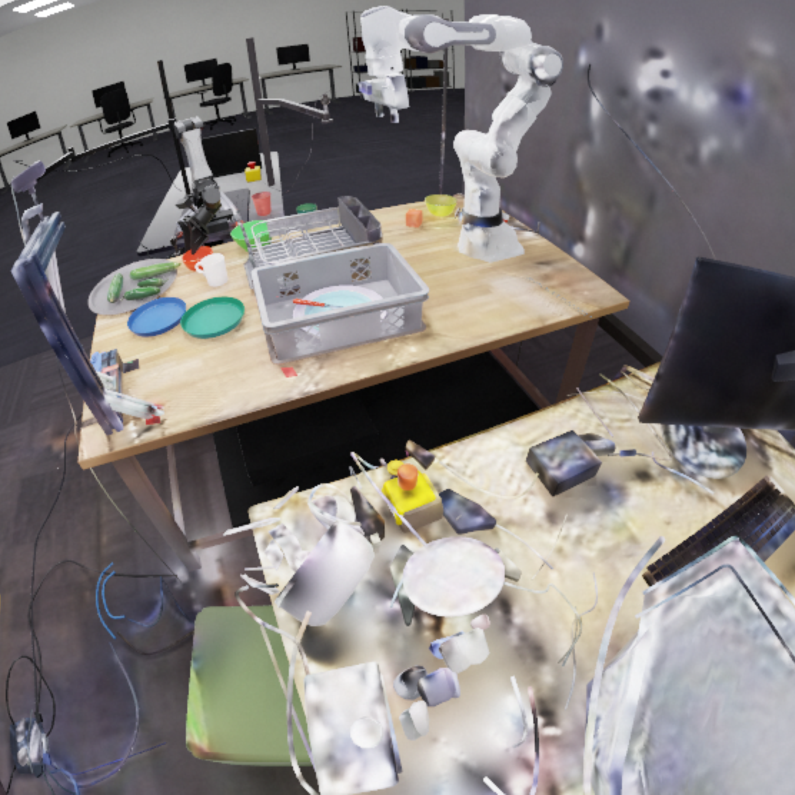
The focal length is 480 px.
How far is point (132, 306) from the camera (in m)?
1.39
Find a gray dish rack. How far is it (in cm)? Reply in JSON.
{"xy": [285, 252], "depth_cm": 150.5}
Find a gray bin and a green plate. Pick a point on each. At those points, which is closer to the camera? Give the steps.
Gray bin: at (399, 305), depth ≈ 109.3 cm
Green plate: at (205, 319), depth ≈ 129.7 cm
Depths: 109.3 < 129.7
Closer to the camera: gray bin
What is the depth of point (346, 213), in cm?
144.4
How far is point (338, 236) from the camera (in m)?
1.54
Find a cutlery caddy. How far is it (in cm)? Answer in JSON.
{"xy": [368, 222], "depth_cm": 137.9}
